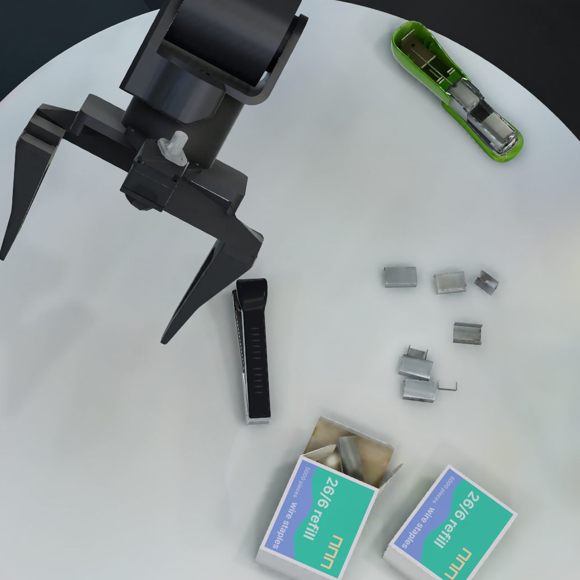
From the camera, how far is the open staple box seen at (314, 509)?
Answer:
The z-distance from the camera to the open staple box seen at (314, 509) is 164 cm.
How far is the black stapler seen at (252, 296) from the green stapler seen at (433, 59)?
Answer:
A string stretched from the black stapler seen at (252, 296) to the green stapler seen at (433, 59) would measure 23 cm.
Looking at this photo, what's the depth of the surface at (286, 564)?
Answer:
From where the picture was taken, the surface at (286, 564) is about 164 cm away.
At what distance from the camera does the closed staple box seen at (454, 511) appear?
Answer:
The closed staple box seen at (454, 511) has a depth from the camera of 165 cm.
